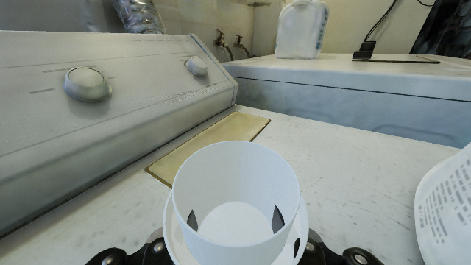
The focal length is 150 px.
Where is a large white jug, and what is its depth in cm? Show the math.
Position in the image: (309, 36)
Opposite edges: (277, 27), (325, 32)
Apparent span = √((325 - 277)² + (32 - 27)²) = 48 px
Actual span ≈ 18.1 cm
Distance from the camera = focal length × actual span / apparent span = 150 × 18.1 / 48 = 56.6 cm
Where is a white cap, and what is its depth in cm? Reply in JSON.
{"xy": [206, 180], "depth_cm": 10.3}
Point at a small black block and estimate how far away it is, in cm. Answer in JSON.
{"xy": [366, 46], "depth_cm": 55.0}
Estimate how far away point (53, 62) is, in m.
0.179
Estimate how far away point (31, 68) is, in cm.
16.5
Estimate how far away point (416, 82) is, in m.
0.279
